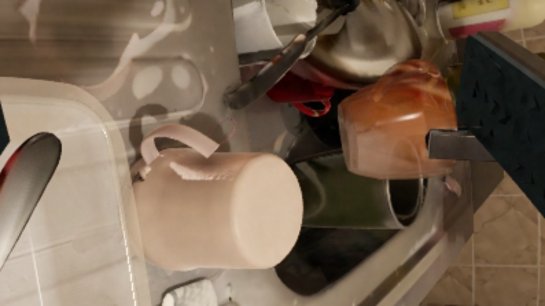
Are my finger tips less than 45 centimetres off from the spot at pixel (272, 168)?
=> yes
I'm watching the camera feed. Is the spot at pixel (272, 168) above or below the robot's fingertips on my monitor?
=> The spot at pixel (272, 168) appears below the robot's fingertips in the photo.
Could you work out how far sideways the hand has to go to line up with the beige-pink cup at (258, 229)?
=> 2.2 centimetres to the right, roughly.
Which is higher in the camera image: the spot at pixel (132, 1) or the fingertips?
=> In the camera image, the spot at pixel (132, 1) appears higher than the fingertips.
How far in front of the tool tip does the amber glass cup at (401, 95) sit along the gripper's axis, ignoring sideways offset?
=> Around 22.6 centimetres forward.
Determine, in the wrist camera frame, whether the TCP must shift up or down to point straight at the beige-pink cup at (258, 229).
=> Move the hand down.
